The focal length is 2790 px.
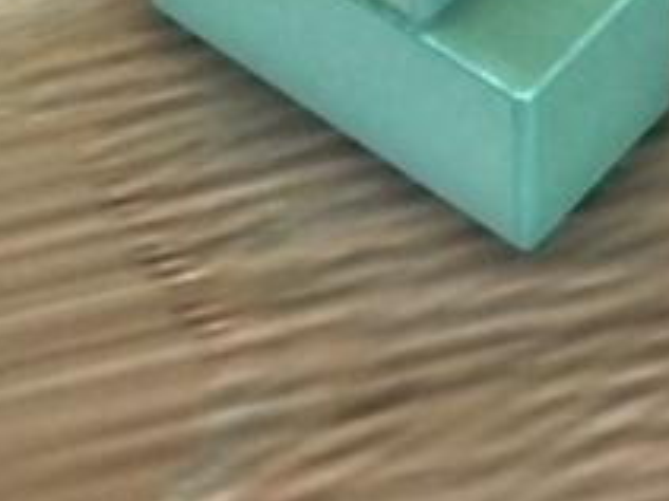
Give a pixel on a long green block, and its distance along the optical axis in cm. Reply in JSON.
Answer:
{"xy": [556, 45], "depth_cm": 29.9}

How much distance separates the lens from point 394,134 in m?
0.32

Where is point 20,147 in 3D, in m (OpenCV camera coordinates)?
(-0.037, -0.012, 0.334)

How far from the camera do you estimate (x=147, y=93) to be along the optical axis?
1.105ft

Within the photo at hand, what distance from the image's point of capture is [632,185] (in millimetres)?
324

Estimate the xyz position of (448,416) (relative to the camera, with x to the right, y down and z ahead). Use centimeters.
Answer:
(1.3, 1.8, 30.9)

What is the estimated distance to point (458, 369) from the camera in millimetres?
312

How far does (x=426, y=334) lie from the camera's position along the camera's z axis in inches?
12.40

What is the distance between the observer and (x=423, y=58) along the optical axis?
304 mm

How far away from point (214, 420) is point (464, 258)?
0.04 m

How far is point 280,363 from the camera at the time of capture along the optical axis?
314 millimetres

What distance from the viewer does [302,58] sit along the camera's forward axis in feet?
1.06
